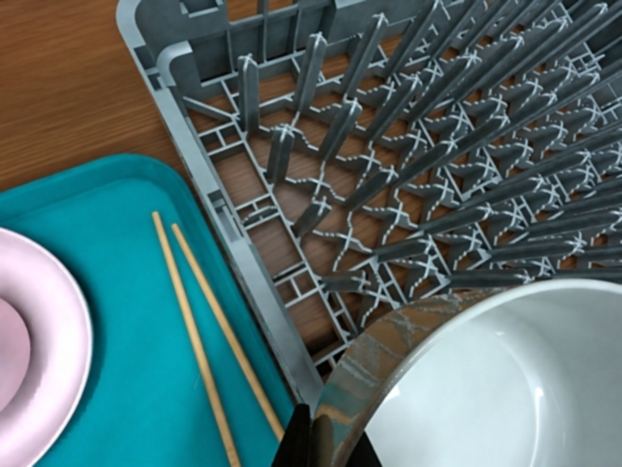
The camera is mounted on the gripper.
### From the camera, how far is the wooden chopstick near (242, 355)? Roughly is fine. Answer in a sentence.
The camera is separated from the wooden chopstick near (242, 355) by 24 cm.

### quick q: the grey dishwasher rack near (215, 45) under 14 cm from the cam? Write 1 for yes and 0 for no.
0

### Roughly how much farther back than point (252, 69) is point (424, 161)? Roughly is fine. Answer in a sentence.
Point (424, 161) sits deeper in the scene than point (252, 69), by 4 cm.

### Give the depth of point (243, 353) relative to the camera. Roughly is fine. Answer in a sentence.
The photo places point (243, 353) at a depth of 24 cm.

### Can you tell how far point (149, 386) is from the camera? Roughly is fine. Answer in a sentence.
Point (149, 386) appears at a camera distance of 23 cm.

